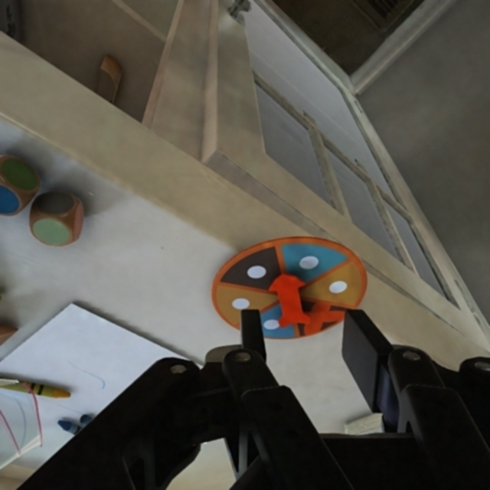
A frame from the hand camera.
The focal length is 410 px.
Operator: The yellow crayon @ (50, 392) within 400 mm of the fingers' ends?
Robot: Yep
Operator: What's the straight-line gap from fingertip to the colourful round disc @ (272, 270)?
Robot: 77 mm
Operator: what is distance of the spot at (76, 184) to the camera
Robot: 197 mm
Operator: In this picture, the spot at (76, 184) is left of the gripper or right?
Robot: Left
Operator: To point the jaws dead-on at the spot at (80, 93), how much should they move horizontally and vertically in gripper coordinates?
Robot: Left by 108 mm and up by 100 mm
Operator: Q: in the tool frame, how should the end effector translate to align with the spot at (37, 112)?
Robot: Left by 116 mm and up by 87 mm
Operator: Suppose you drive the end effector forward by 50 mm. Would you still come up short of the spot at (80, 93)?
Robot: Yep
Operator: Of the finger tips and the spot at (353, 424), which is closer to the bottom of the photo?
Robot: The spot at (353, 424)
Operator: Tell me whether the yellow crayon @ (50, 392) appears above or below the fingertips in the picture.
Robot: Below
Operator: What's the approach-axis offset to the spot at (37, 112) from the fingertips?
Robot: 47 mm
